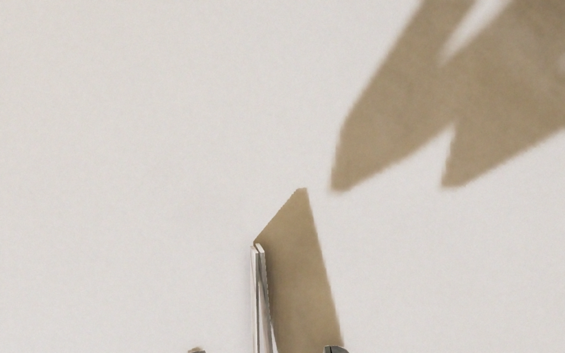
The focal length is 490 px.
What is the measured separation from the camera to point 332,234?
0.12m

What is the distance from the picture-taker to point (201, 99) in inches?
4.30

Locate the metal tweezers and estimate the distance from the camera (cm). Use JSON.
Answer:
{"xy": [257, 260], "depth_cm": 10.7}

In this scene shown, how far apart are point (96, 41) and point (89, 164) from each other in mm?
27

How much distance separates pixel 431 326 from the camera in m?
0.12

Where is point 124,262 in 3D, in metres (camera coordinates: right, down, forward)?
(-0.037, 0.020, 0.116)

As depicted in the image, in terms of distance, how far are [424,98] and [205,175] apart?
53 mm

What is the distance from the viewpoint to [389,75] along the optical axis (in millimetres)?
109

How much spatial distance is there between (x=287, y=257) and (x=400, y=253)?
0.03 meters

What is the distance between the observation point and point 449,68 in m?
0.11

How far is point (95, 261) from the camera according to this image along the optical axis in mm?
116

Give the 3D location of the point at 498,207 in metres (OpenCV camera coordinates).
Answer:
(0.051, 0.007, 0.116)

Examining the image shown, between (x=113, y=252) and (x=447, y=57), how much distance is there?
0.292 ft

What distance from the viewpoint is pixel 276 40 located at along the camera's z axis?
10.7 cm

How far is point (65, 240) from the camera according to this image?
0.12 meters
